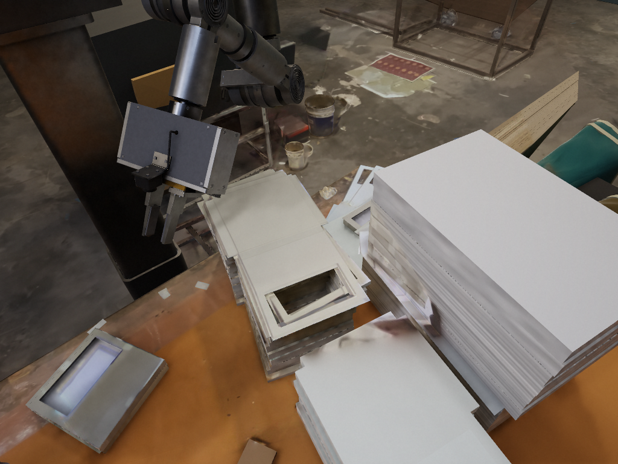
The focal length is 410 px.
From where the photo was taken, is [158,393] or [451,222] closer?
[451,222]

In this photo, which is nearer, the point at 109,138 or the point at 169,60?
the point at 109,138

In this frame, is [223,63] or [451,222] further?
[223,63]

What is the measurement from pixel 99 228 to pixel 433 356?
2.483 feet

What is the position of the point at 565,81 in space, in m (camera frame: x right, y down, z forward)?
(0.866, -0.506, 1.379)

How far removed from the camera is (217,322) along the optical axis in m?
0.671

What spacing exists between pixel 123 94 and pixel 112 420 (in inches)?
58.76

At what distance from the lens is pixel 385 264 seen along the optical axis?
1.898ft

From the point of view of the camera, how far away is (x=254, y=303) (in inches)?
20.42

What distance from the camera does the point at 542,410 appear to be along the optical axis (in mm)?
556

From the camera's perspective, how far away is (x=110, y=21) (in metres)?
1.627

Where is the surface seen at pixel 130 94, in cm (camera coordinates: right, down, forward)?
(-74.5, -57.2, 170.2)

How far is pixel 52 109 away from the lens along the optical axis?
2.330 feet

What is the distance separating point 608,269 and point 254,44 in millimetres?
555

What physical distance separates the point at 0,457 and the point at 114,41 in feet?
4.928

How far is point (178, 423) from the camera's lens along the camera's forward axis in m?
0.561

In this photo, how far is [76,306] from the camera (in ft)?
6.138
